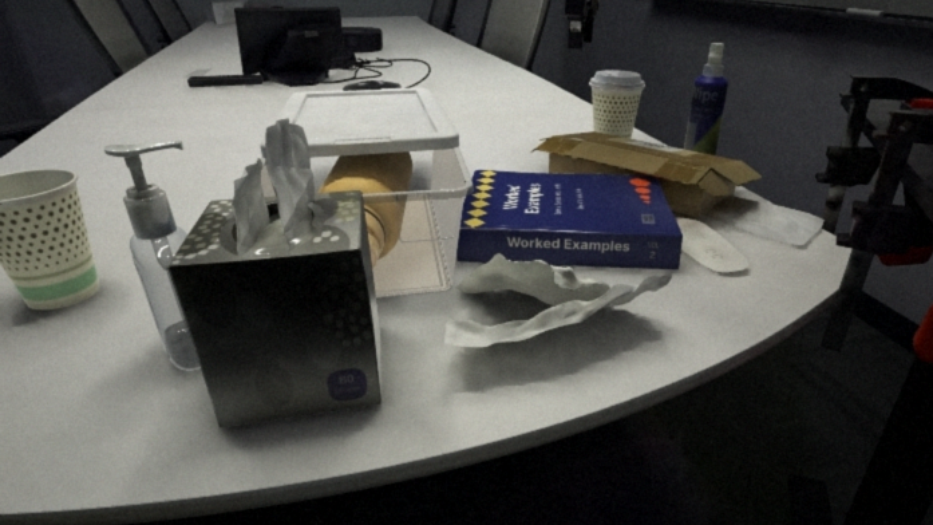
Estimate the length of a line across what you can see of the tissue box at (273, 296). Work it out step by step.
True size ≈ 13.6 cm
Opposite edges: (264, 229), (291, 417)
Size in pixels = √((291 - 264)² + (417 - 229)²) = 190 px
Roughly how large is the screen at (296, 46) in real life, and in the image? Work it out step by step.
True size ≈ 26.4 cm
Opposite edges: (239, 48), (343, 45)
Size in pixels = √((343 - 239)² + (48 - 45)²) = 104 px
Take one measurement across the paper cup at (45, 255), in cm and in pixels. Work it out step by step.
True size ≈ 13.5 cm
Opposite edges: (28, 170), (56, 307)
Size in pixels = √((56 - 28)² + (307 - 170)²) = 140 px
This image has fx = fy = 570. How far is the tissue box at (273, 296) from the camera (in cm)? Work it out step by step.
Depth = focal length · true size / size in pixels = 570 · 13.6 / 190 = 40.8 cm
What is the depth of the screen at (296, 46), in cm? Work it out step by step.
Depth = focal length · true size / size in pixels = 570 · 26.4 / 104 = 144.7 cm
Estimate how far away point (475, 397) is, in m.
0.434
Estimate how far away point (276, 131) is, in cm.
37.0
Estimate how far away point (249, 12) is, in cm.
139.9
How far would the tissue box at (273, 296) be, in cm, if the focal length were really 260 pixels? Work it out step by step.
Depth = focal length · true size / size in pixels = 260 · 13.6 / 190 = 18.6 cm
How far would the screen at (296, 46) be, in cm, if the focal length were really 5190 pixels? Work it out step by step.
Depth = focal length · true size / size in pixels = 5190 · 26.4 / 104 = 1317.5 cm
